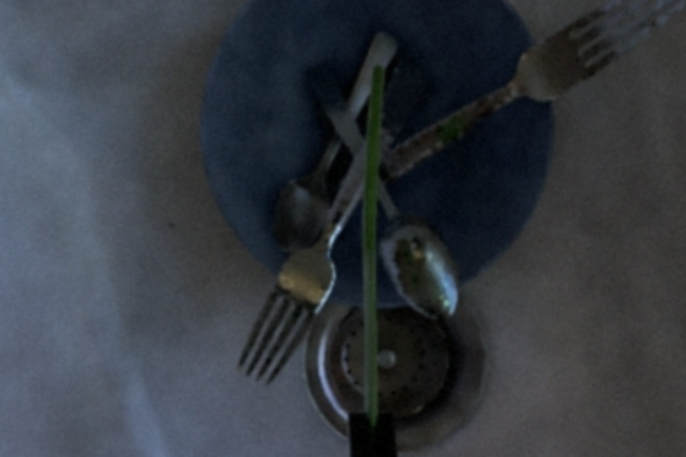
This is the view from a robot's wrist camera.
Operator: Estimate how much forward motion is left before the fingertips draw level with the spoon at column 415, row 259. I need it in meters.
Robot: Approximately 0.106 m
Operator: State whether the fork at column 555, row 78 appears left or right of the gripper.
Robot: Right
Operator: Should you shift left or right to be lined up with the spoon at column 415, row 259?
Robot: Right
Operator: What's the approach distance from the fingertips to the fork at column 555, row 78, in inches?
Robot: Approximately 5.2 in
